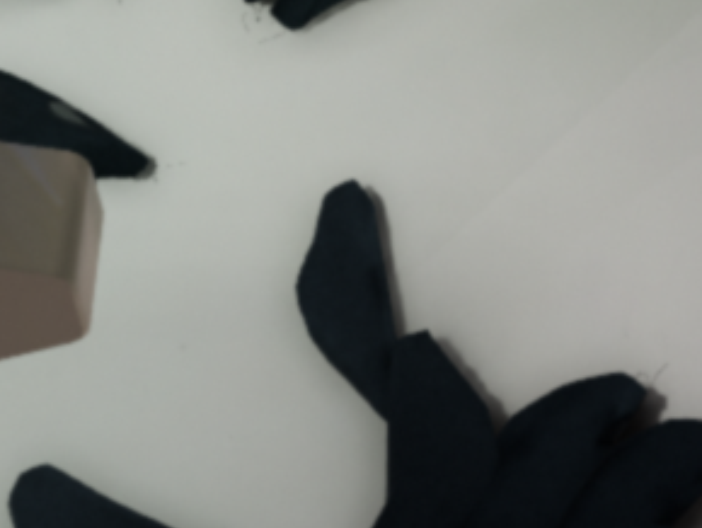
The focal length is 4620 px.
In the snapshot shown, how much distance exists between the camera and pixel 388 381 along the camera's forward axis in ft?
3.61

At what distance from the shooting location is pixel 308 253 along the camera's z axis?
1.13 meters

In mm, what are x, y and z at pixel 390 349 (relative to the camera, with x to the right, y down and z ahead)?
(10, 21, 1104)

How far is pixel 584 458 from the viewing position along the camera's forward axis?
42.19 inches

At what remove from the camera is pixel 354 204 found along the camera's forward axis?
1.13m

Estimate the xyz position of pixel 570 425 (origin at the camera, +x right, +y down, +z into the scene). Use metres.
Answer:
(0.051, 0.037, 1.078)

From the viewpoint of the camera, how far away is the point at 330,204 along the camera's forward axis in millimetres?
1131

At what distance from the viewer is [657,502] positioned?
3.472 ft

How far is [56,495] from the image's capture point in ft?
3.62

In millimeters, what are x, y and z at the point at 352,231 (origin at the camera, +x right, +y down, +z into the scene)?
(0, -8, 1124)

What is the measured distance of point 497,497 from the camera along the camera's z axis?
107.2cm

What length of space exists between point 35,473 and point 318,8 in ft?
0.48

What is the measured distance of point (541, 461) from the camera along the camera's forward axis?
42.28 inches
